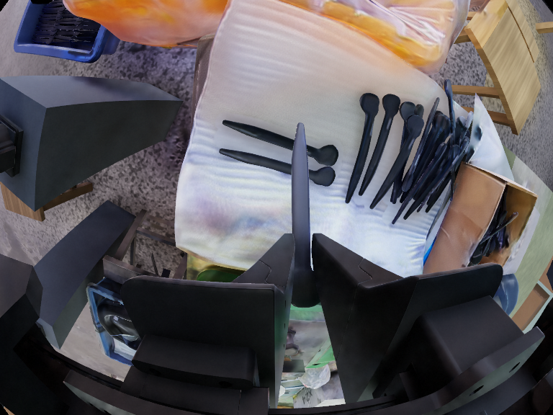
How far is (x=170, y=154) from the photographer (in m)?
0.69

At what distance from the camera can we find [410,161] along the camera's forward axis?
0.20 meters

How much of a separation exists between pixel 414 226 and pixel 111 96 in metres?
0.48

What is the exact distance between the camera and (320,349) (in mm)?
260

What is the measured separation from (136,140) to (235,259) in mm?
441

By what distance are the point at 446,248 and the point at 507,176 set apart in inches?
6.18

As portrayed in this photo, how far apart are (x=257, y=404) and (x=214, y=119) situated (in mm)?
178

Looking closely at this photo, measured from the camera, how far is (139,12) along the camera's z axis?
124mm

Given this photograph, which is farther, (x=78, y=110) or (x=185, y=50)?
(x=185, y=50)

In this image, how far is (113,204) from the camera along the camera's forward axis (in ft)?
2.42

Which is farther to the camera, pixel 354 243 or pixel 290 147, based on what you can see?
pixel 354 243

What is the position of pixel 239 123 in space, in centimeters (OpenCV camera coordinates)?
(-2.8, -6.4, 16.9)

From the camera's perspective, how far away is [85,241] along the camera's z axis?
0.53 meters

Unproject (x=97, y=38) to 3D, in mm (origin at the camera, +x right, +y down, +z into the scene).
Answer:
(-291, -275, 228)

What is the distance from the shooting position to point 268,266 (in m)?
0.07

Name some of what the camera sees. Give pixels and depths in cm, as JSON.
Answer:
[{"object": "blue tray", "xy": [107, 45], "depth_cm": 27.1}, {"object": "slender black rod", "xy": [284, 168], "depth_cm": 18.7}]

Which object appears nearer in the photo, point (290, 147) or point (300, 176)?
point (300, 176)

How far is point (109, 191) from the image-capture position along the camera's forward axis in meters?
0.72
